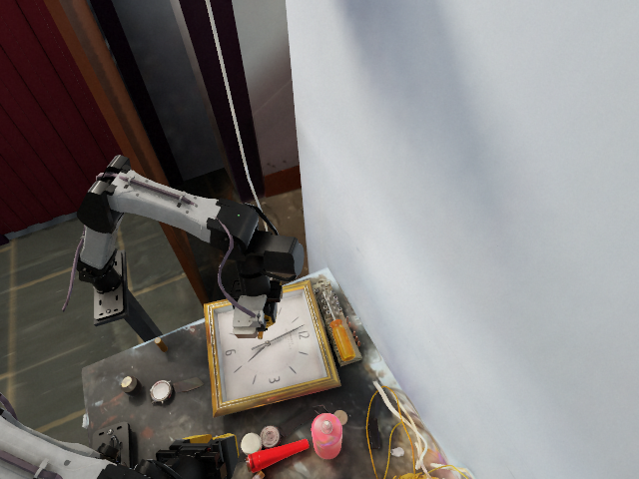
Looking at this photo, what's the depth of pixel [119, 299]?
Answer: ~962 mm
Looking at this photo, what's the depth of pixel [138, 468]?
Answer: ~439 mm
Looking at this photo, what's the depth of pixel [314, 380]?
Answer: ~821 mm
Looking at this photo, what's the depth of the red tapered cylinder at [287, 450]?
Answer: ~760 mm
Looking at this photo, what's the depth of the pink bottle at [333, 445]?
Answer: ~681 mm
